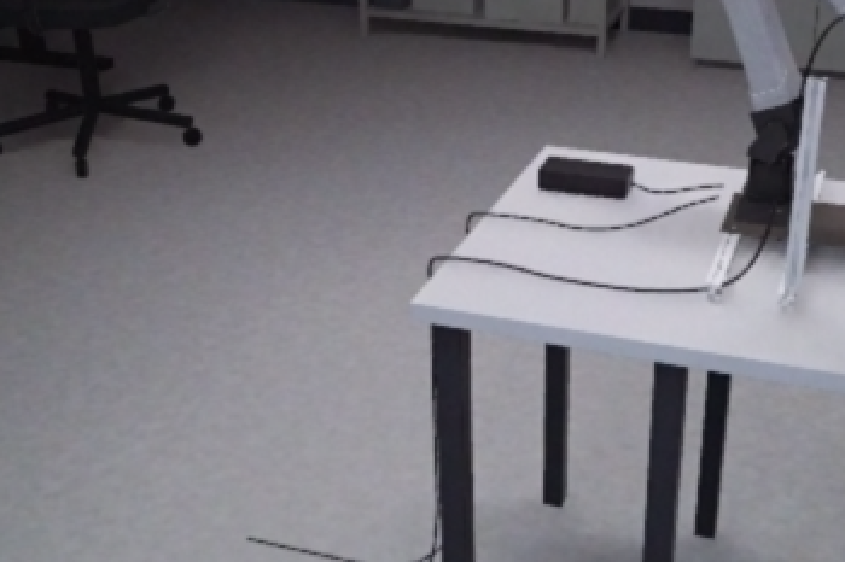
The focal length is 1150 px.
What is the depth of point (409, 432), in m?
2.23
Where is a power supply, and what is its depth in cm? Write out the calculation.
Location: (563, 167)
Opposite edges: (538, 172), (632, 183)
Span in pixels = sqrt((632 - 538)^2 + (183 - 172)^2) = 95 px
Actual span ≈ 13.4 cm
Depth = focal length * actual span / span in pixels = 1150 * 13.4 / 95 = 162.2 cm
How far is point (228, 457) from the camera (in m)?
2.16
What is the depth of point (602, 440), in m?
2.21
